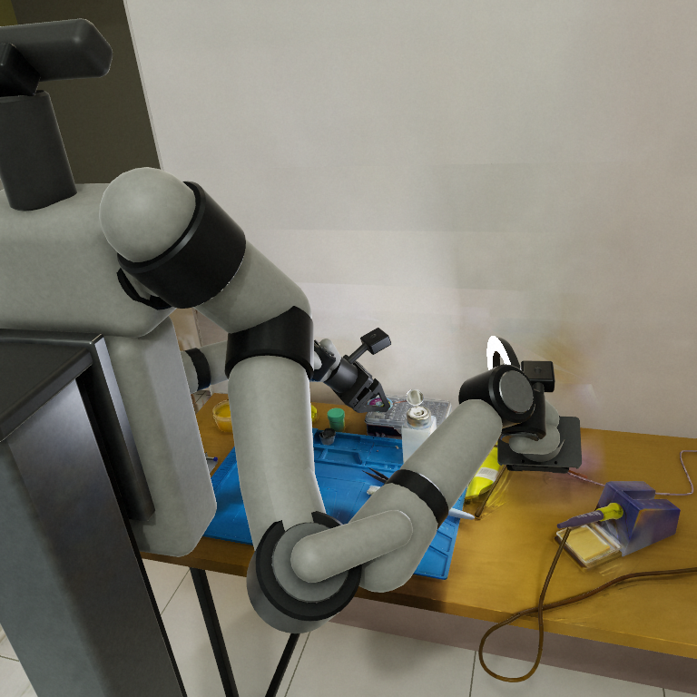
[request] At what distance from the camera does pixel [478, 123] appear in centimeters? Just the number.
[reply] 102.7
[request] From where the camera stands, is pixel [575, 269] or the yellow sponge at [590, 545] closer?
[reply] yellow sponge at [590, 545]
[request] Do you think pixel [284, 193] or the soldering iron stand at [636, 497] is closer to the camera?
[reply] soldering iron stand at [636, 497]
[request] Give the depth of pixel [170, 64] relative to the camera. [centimeters] Just the number.
[reply] 112.6
[request] Compute the depth of pixel [664, 395] in camera coordinates. [centimeters] Just the number.
[reply] 115.9
[request] distance from camera to pixel [607, 390] in centimeters? Just the number.
[reply] 118.7
[request] Say the depth of pixel [485, 279]. [centimeters] Just the number.
[reply] 115.1
[request] distance the soldering iron stand at [636, 497] and the yellow sponge at [590, 545]
[centimeters] Just the number.
[reply] 10.8
